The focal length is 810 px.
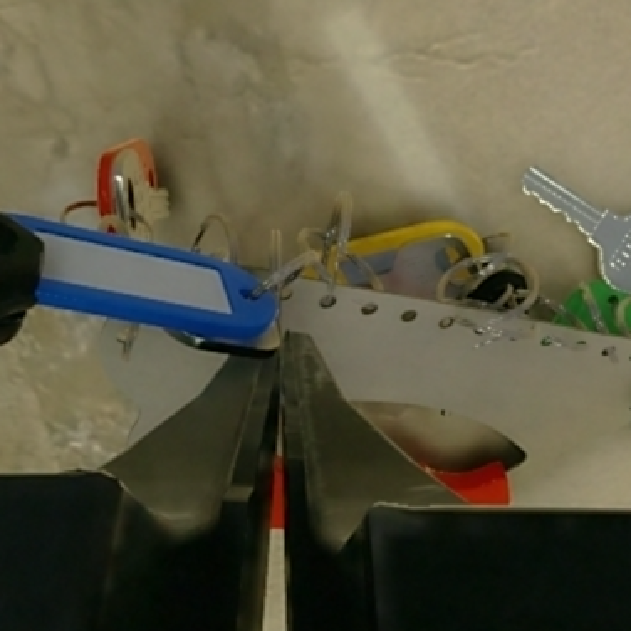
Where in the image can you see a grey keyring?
[579, 401]

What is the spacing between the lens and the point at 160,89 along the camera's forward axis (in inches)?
8.24

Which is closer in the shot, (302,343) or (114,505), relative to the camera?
(114,505)

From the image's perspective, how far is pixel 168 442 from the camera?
9.1 centimetres

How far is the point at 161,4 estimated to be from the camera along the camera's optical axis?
0.666ft

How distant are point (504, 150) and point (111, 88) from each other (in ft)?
0.339

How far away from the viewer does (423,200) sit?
0.219m

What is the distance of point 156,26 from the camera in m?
0.205

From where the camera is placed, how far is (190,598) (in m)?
0.059

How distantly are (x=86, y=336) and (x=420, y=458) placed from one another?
104 millimetres

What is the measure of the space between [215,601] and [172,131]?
0.531 ft

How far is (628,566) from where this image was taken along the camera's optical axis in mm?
34

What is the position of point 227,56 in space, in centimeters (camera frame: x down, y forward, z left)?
(-6.6, 20.7, 2.2)

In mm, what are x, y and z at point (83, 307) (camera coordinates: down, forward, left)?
(-1, 110, 31)

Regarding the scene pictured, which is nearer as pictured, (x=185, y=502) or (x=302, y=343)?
(x=185, y=502)

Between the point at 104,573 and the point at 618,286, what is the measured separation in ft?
0.685

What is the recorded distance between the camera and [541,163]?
8.51 inches
